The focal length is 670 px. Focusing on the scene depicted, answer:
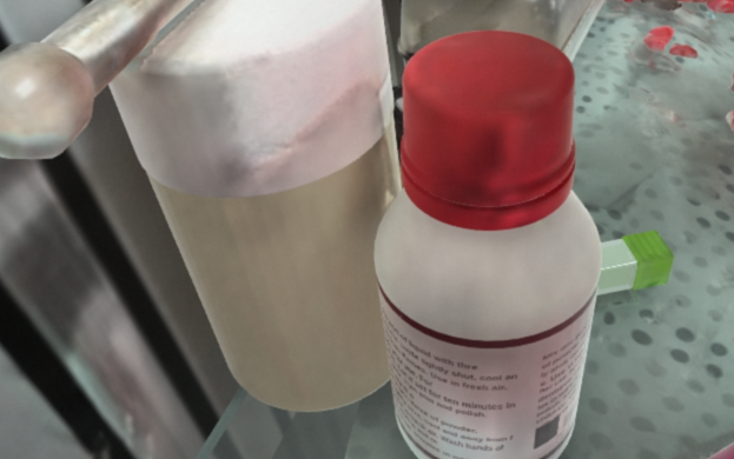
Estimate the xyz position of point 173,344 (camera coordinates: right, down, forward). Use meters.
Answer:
(-0.052, 0.031, 0.182)

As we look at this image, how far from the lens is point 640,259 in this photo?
194 mm

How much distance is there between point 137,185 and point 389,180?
0.199 feet

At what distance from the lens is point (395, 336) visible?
137 millimetres

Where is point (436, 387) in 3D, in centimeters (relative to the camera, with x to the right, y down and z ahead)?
(1.4, 3.2, 13.6)

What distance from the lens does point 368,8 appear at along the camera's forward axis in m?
0.12

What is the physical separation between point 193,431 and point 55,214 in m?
0.08

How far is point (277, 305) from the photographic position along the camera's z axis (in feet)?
0.49

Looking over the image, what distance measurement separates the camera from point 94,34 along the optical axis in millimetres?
101

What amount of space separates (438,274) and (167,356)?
0.305ft

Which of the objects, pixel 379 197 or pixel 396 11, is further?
pixel 396 11

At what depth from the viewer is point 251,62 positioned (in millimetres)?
112

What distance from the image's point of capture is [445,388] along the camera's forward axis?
0.14m

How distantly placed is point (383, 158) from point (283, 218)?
0.085 feet

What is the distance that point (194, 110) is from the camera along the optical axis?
0.12 meters

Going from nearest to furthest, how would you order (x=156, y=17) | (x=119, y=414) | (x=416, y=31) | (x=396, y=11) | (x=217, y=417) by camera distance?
(x=156, y=17)
(x=119, y=414)
(x=217, y=417)
(x=416, y=31)
(x=396, y=11)

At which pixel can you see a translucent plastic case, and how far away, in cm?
(577,41), 29.3 cm

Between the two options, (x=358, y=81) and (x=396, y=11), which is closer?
(x=358, y=81)
